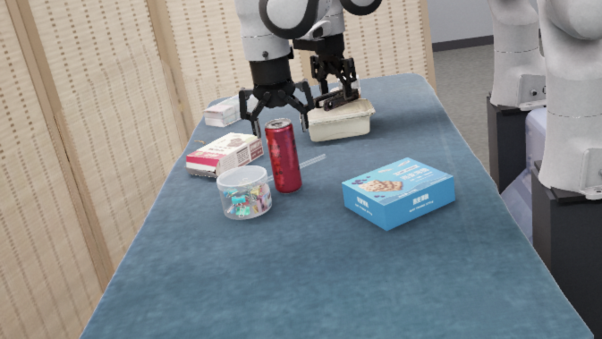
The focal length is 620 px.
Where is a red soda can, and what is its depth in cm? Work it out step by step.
Location: (275, 139)
Edge pixels: (277, 119), (289, 193)
Size in pixels = √((289 - 277)² + (193 - 119)²) = 75 px
Real size ≈ 15.3 cm
Distance = focal length · real size / size in pixels = 620 · 15.3 / 75 = 126.5 cm
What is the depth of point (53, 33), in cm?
177.6
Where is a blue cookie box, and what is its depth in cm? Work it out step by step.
Location: (395, 194)
Edge pixels: (353, 211), (448, 174)
Size in pixels = √((448 - 353)² + (211 - 174)²) = 102 px
Real size ≈ 18.8 cm
Distance = focal length · real size / size in pixels = 620 · 18.8 / 102 = 114.3 cm
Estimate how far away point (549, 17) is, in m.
1.072
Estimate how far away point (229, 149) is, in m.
1.431
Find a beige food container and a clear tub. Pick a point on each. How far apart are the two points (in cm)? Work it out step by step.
Beige food container: pixel (343, 129), depth ≈ 153.2 cm
Clear tub: pixel (248, 203), depth ≈ 118.1 cm
Gap in the image plane ≈ 23.3 cm
Depth gap = 153.2 - 118.1 = 35.1 cm
Total distance = √(gap in the image plane² + depth gap²) = √(23.3² + 35.1²) = 42.1 cm
